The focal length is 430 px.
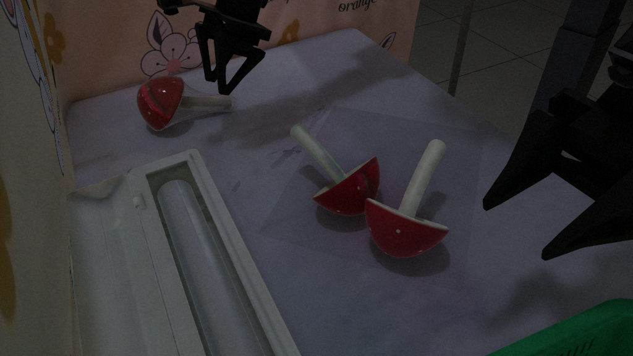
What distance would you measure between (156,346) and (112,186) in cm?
22.2

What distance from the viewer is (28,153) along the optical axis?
214mm

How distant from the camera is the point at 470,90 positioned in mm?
2112

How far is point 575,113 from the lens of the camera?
1.070 ft

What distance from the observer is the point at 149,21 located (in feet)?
2.50

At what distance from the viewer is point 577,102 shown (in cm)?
31.7

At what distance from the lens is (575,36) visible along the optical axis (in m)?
0.53

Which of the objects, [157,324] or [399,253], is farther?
[399,253]

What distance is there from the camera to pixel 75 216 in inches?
18.57

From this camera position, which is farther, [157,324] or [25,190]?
[157,324]

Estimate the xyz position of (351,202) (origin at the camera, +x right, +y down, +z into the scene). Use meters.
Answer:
(0.040, 0.028, 0.498)

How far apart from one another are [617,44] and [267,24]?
28.20 inches

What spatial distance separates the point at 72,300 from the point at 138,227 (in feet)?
0.30

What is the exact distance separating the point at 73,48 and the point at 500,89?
190.9 centimetres

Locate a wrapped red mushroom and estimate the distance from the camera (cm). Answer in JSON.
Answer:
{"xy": [154, 96], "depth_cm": 65.1}

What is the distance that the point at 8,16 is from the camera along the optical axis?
22.9 cm

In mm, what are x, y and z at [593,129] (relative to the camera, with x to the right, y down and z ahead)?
(191, -33, 297)

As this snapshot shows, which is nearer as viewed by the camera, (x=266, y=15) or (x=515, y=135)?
(x=266, y=15)
